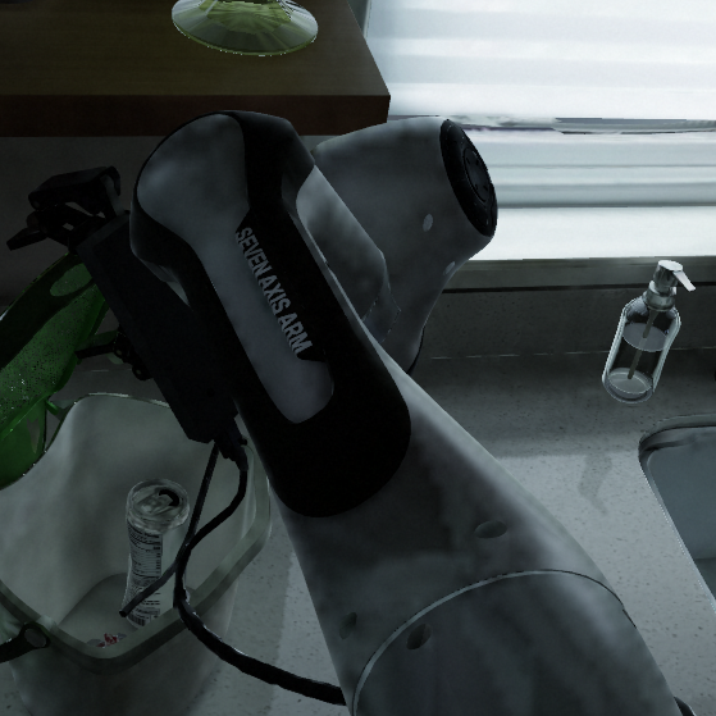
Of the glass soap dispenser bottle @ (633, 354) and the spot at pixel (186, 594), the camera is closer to the spot at pixel (186, 594).
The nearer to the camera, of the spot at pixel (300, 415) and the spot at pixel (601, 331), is the spot at pixel (300, 415).
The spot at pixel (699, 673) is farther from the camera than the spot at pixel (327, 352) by 28.3 inches.
